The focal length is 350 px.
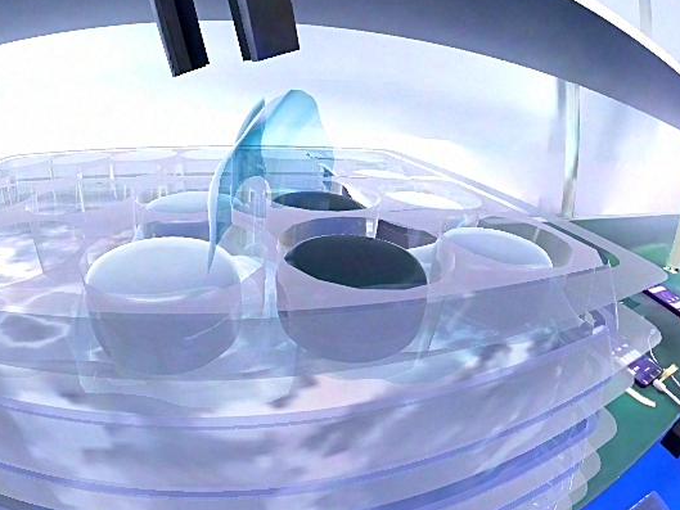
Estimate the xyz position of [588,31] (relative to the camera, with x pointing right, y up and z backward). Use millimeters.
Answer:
(386, 320, -365)

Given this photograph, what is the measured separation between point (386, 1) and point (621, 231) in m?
1.064

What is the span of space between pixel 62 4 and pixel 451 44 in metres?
0.782

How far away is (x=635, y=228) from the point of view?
0.992m

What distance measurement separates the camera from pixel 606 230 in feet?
3.060

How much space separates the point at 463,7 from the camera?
40.4 centimetres

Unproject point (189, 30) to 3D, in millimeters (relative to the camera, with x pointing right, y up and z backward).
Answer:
(-86, 126, -159)

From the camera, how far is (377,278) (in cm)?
11.4

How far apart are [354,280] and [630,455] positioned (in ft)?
1.241

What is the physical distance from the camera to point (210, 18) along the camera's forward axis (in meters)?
0.542

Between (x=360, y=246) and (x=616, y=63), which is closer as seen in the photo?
(x=360, y=246)

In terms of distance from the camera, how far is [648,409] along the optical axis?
0.285m

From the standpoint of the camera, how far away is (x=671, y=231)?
989mm

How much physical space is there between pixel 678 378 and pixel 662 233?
1025 millimetres

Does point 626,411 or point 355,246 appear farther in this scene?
point 626,411

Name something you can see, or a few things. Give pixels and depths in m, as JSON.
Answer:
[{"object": "containers", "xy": [437, 201], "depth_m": 0.208}]

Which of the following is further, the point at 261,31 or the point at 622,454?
the point at 622,454

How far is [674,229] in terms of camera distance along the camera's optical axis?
1029 mm
